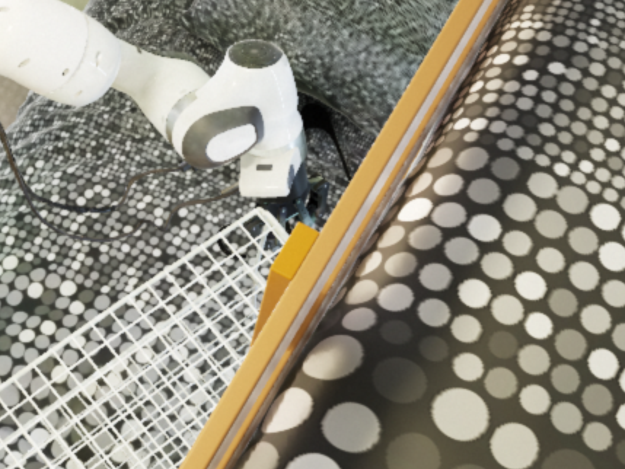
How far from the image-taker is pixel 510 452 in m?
1.69

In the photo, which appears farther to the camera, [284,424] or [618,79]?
[618,79]

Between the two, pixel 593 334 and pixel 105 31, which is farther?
pixel 105 31

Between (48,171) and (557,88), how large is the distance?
113.2 centimetres

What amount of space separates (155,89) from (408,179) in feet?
2.29

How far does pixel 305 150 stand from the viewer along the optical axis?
2.57m

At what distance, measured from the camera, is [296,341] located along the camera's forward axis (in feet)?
5.72

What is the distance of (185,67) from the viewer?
8.254ft

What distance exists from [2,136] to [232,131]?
1.049 ft

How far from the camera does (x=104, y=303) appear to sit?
2.69m

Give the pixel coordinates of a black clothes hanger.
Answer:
(318, 112)

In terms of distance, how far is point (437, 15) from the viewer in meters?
2.75

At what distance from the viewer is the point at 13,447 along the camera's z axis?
2.59 meters

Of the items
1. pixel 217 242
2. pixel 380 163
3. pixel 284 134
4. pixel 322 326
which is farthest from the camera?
pixel 217 242

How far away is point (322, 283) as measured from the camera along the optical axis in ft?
5.44

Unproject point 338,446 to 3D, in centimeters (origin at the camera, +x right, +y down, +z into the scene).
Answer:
(2.3, 18.2, 167.7)

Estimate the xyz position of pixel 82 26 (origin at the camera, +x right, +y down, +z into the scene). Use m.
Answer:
(-0.268, -0.242, 2.277)

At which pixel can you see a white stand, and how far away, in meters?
[270,227], 2.329 meters

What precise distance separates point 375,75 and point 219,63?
246 millimetres
